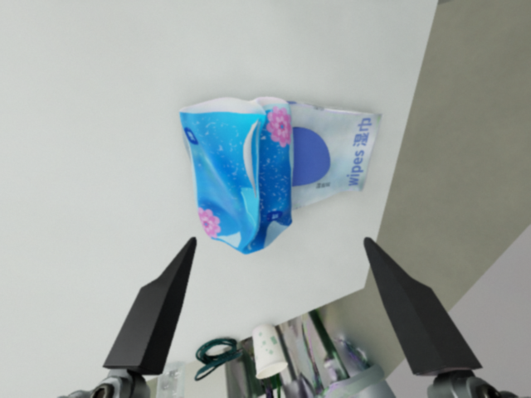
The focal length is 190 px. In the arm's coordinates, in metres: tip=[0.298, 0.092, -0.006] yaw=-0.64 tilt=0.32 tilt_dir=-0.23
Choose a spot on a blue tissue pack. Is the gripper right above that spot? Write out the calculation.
Blue tissue pack: at (236, 133)
Where the gripper would land: (258, 186)
Error right in the picture: about -0.013 m
Error up in the picture: about 0.040 m
Picture right, in the arm's axes = (cos(yaw), sin(yaw)) = (cos(-0.64), sin(-0.64)) = (0.802, -0.597)
Picture up, in the arm's axes = (-sin(yaw), cos(yaw)) = (0.597, 0.802)
Move = error right * picture right + error up * picture up = -0.013 * (0.802, -0.597) + 0.040 * (0.597, 0.802) = (0.013, 0.040) m
Target = tip + move = (0.298, 0.092) + (0.013, 0.040) = (0.311, 0.132) m
Length of the move = sqrt(0.013^2 + 0.040^2) = 0.042 m
Lined up (within 0.02 m)? 0.042 >= 0.02, so no
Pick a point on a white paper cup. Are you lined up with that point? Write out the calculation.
White paper cup: at (264, 337)
Where the gripper would land: (258, 186)
Error right in the picture: about 0.016 m
Error up in the picture: about -0.433 m
Picture right, in the arm's axes = (cos(yaw), sin(yaw)) = (cos(-0.64), sin(-0.64)) = (0.802, -0.597)
Picture up, in the arm's axes = (-sin(yaw), cos(yaw)) = (0.597, 0.802)
Move = error right * picture right + error up * picture up = 0.016 * (0.802, -0.597) + (-0.433) * (0.597, 0.802) = (-0.246, -0.357) m
Target = tip + move = (0.298, 0.092) + (-0.246, -0.357) = (0.052, -0.265) m
Length of the move = sqrt((-0.246)^2 + (-0.357)^2) = 0.434 m
Lined up (within 0.02 m)? 0.434 >= 0.02, so no
